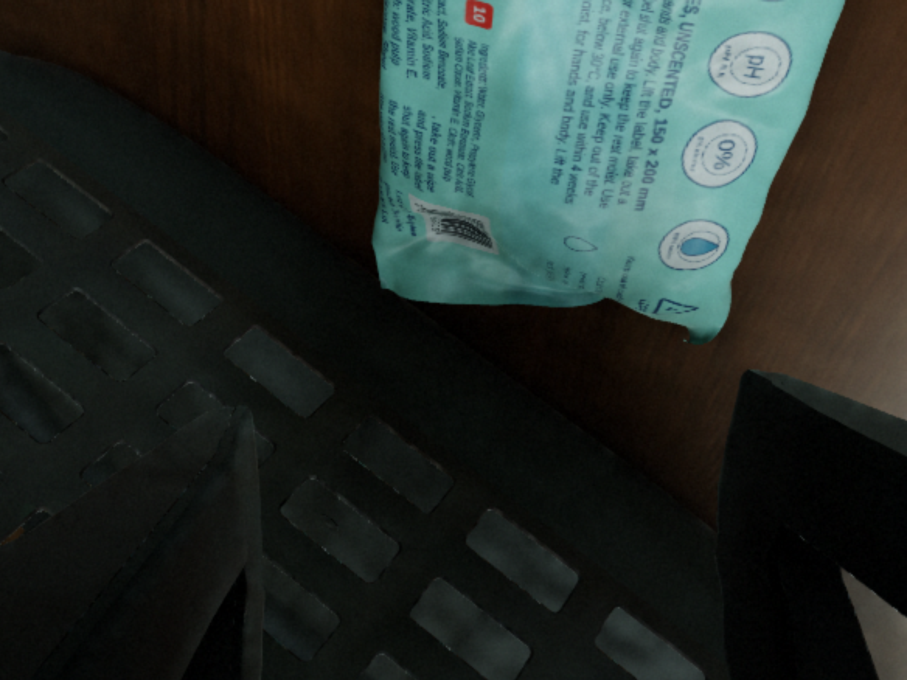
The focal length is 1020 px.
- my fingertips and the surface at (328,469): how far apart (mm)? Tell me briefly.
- Roughly 139 millimetres.
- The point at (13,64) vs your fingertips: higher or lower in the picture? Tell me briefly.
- In the picture, the point at (13,64) appears higher than the fingertips.
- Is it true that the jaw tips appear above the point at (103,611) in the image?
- Yes.
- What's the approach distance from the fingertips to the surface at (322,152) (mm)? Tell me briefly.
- 181 millimetres more.
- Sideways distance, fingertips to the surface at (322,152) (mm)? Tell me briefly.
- From here, 31 millimetres left.
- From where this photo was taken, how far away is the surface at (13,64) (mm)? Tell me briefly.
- It's roughly 279 millimetres from the lens.
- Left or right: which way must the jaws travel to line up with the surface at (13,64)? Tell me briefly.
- Confirmed: left.
